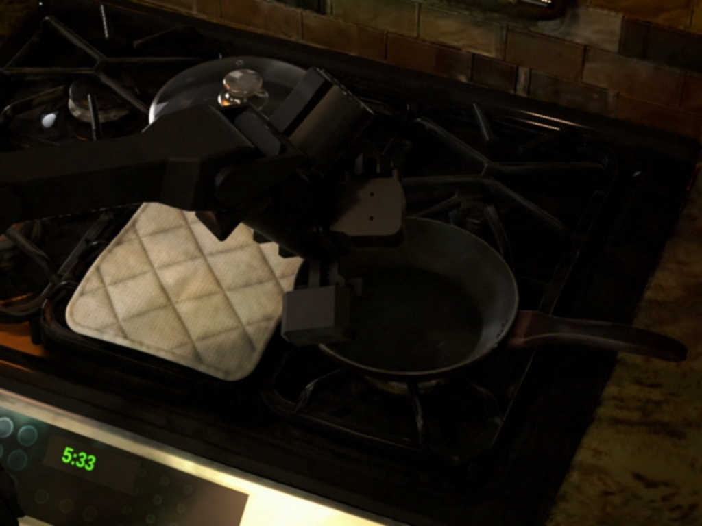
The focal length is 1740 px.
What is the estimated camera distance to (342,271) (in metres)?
1.61

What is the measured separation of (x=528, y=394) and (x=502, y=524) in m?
0.17

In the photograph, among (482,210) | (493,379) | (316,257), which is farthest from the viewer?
(482,210)

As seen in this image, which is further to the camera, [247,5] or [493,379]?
[247,5]

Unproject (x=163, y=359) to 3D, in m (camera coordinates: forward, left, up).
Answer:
(1.636, 0.176, -0.091)

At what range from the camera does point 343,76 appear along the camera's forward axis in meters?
1.89

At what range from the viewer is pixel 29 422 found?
5.151 ft

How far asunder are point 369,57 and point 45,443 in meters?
0.64

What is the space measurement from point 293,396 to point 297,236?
28.6cm

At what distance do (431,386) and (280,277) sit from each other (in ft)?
0.56

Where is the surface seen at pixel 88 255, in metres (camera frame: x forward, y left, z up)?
(1.660, 0.251, 0.008)

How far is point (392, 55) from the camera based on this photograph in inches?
76.77

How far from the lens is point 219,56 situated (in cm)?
191.2

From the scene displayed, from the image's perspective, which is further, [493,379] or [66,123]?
[66,123]

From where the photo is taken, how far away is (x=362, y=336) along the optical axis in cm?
156.2

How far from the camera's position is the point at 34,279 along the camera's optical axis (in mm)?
1712

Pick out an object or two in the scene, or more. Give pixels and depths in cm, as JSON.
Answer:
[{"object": "stovetop", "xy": [114, 20], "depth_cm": 195.9}]

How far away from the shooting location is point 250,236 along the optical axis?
1645mm
